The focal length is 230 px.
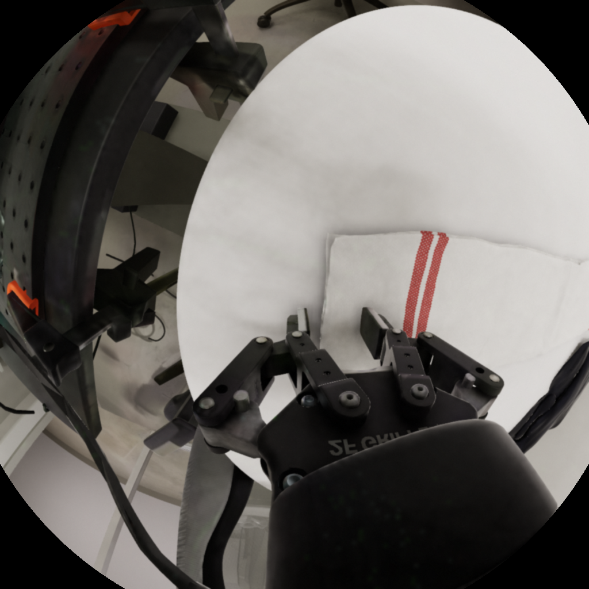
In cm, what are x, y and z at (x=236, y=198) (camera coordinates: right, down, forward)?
(-3.8, -6.3, 14.3)

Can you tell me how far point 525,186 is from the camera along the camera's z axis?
5.08 inches

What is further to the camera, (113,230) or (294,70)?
(113,230)

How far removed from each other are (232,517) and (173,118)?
1062mm

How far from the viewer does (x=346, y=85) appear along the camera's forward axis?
11.4cm

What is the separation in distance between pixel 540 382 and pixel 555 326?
14.2 centimetres

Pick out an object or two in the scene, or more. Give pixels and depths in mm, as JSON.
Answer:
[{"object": "black cloth", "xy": [521, 427], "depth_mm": 265}]

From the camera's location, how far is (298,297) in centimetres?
16.7

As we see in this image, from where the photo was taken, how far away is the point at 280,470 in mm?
51

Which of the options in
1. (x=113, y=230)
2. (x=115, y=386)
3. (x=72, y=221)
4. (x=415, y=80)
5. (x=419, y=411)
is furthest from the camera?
(x=115, y=386)

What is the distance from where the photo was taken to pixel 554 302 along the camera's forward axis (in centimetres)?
16.5

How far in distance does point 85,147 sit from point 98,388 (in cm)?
192.0

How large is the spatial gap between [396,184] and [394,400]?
0.444 feet

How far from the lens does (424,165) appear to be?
0.133m

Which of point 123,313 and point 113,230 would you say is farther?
point 113,230

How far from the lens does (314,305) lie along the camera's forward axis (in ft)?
0.556

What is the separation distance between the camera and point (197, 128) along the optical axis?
24.63 inches

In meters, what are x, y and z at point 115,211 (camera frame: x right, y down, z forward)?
(-0.828, -0.382, 0.813)
